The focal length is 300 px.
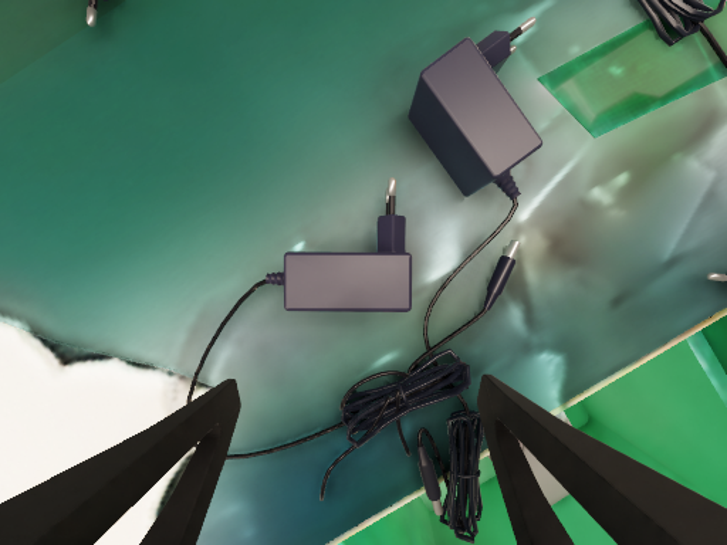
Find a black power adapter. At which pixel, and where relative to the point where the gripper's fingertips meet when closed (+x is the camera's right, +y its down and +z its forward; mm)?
[342, 281], offset (-8, -39, 27)

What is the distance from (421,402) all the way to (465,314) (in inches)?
2.28

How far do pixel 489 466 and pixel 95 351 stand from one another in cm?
71.3

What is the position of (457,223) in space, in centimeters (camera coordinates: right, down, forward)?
(5.6, -2.9, 17.8)

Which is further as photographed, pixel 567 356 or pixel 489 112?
pixel 567 356

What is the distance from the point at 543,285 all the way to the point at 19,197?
0.320 metres

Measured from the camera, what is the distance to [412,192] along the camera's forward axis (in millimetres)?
178

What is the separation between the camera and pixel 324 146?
0.177 m

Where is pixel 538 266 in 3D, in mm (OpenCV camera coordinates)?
(105, -4, 179)

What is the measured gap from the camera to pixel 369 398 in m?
0.174

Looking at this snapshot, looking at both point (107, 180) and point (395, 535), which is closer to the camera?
point (107, 180)

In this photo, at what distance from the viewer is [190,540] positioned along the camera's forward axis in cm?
8.3

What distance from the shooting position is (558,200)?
177 millimetres

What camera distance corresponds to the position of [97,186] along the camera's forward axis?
179mm

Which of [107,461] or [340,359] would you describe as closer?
[107,461]

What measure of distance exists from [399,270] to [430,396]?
3.43 inches

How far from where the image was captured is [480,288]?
0.180 metres

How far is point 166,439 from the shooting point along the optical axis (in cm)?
7.2
